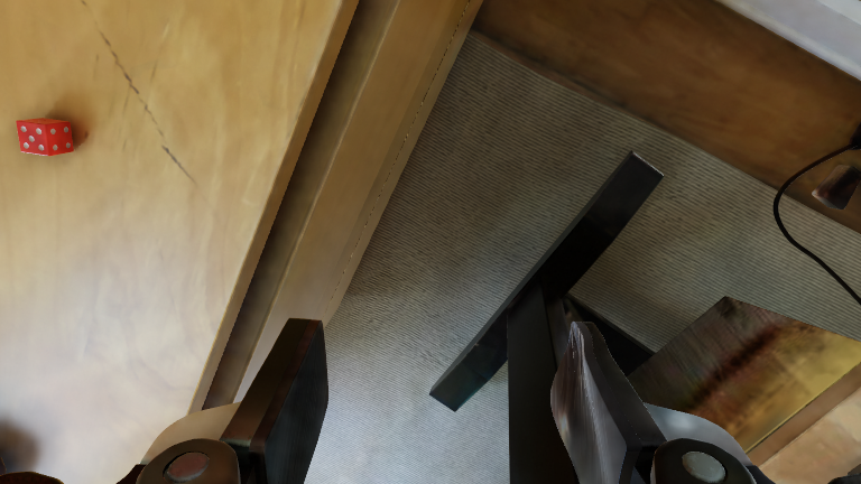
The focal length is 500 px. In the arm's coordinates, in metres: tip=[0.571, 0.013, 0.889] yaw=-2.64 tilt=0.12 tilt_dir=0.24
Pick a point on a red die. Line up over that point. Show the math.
Red die: at (47, 135)
Going straight down, the gripper lands at: (486, 105)
Error right in the picture ≈ -0.186 m
Error up in the picture ≈ 0.033 m (as if seen from straight overhead; perspective puts the point's pixel below the landing spot)
Picture right, in the arm's axes = (cos(yaw), sin(yaw)) = (cos(-2.64), sin(-2.64)) = (-0.877, -0.481)
Picture up, in the arm's axes = (-sin(yaw), cos(yaw)) = (0.481, -0.877)
Move = error right × picture right + error up × picture up = -0.186 × (-0.877, -0.481) + 0.033 × (0.481, -0.877) = (0.179, 0.061) m
Target = tip + move = (0.571, 0.013) + (0.179, 0.061) = (0.750, 0.074) m
Distance to move = √(0.179² + 0.061²) = 0.189 m
Already lined up (within 0.02 m)? 0.189 ≥ 0.02, so no
